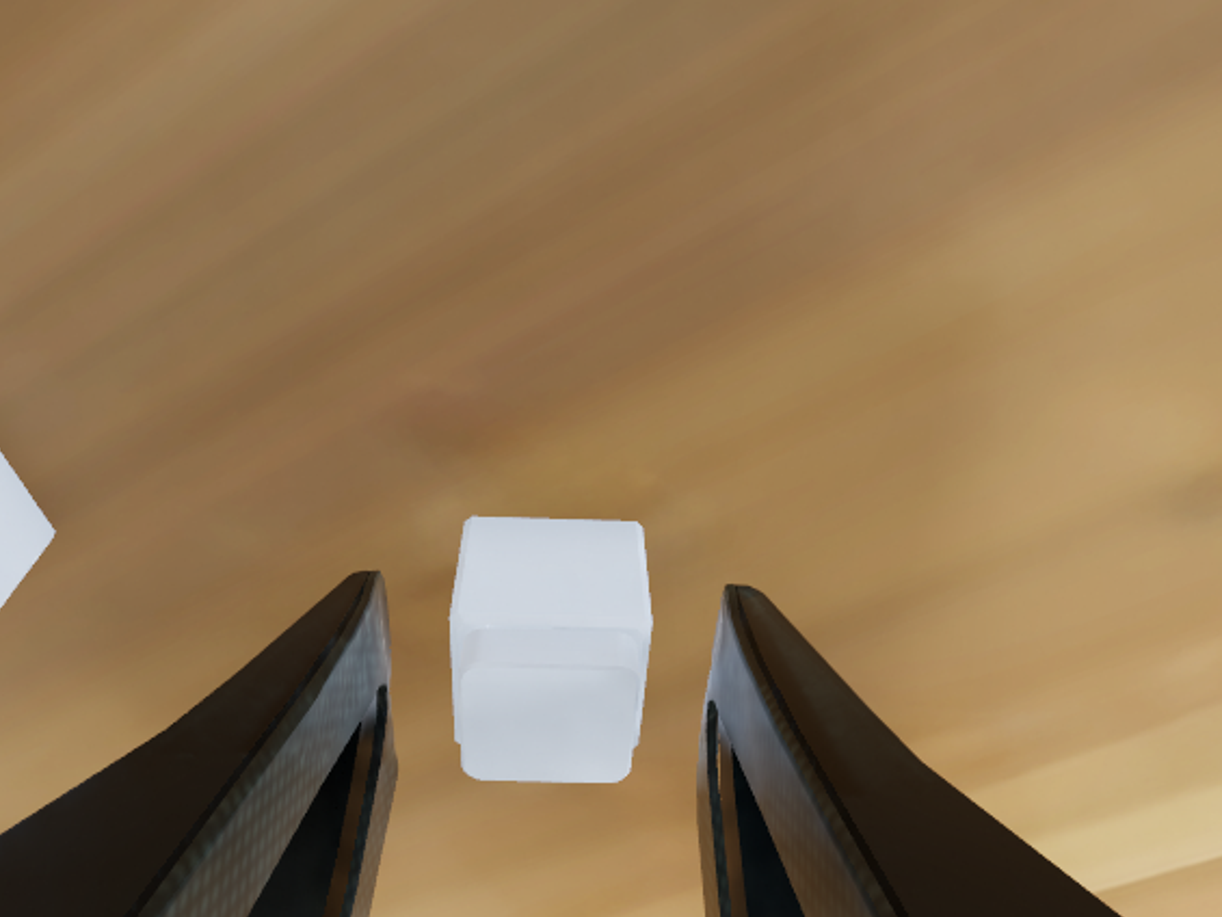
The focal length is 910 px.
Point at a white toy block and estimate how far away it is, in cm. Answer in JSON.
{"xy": [578, 645], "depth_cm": 8.8}
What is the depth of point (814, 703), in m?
0.074
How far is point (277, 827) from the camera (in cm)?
6.4
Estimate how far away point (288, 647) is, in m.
0.080
